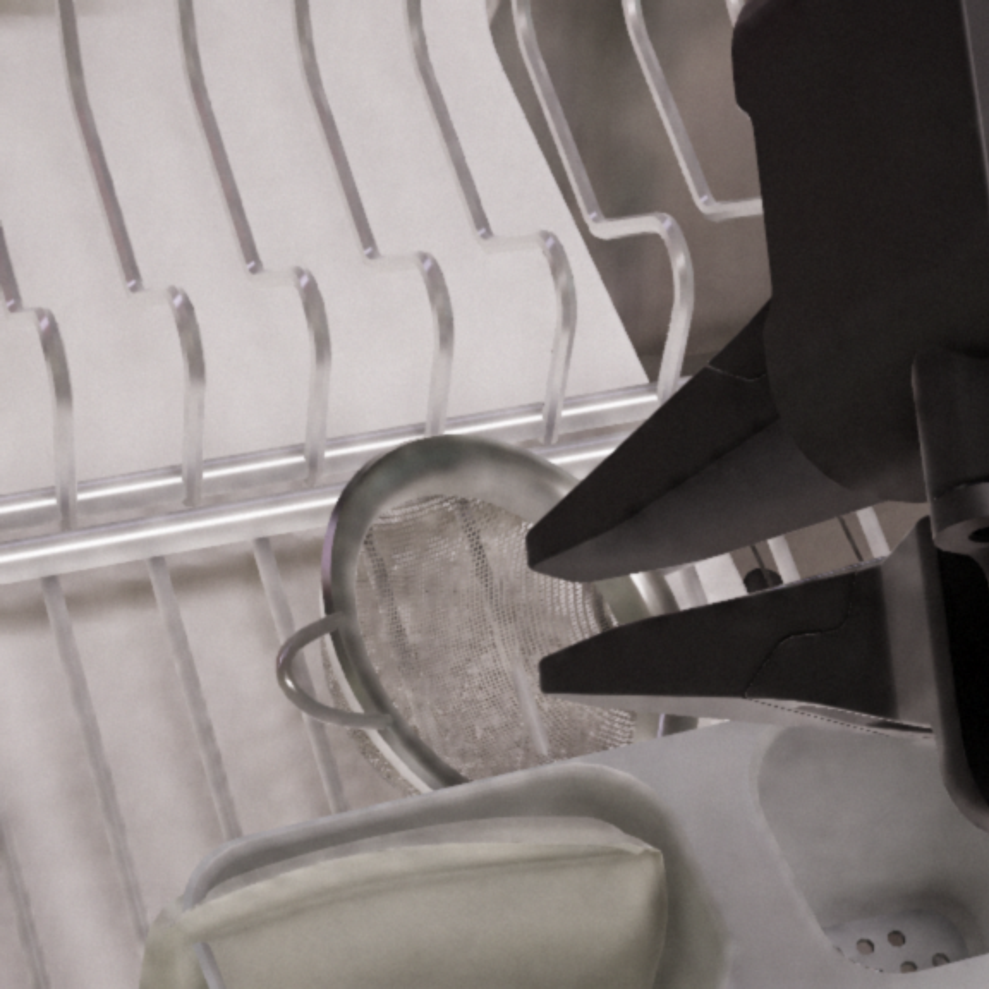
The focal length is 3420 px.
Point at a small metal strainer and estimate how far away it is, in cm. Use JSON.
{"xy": [357, 510], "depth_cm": 58.5}
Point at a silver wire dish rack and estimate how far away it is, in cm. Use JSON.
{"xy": [606, 406], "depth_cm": 65.8}
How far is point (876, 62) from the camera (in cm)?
27.0
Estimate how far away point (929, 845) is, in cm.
58.7
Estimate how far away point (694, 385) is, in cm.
36.7
